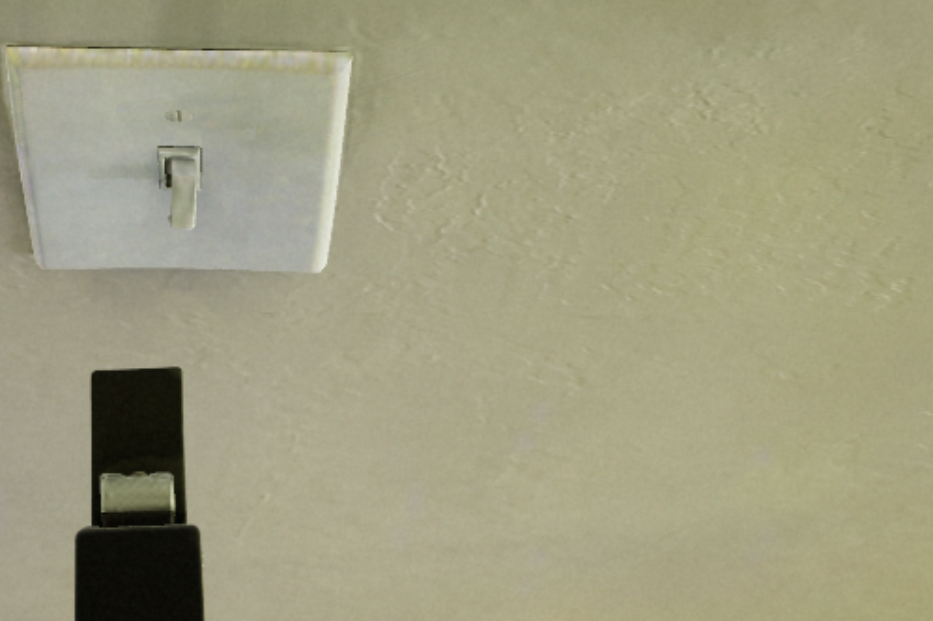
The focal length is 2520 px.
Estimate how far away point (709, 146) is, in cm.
64.2
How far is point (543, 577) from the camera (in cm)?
100.6
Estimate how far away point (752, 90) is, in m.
0.614
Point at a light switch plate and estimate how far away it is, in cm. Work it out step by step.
Location: (273, 187)
Edge pixels: (18, 156), (339, 162)
Span in the image = sqrt((339 - 18)**2 + (162 - 156)**2) = 321 px
Actual span ~ 8.0 cm
Distance = focal length * actual span / span in the image = 2520 * 8.0 / 321 = 62.8 cm
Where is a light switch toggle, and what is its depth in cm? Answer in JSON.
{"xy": [186, 201], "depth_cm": 63.9}
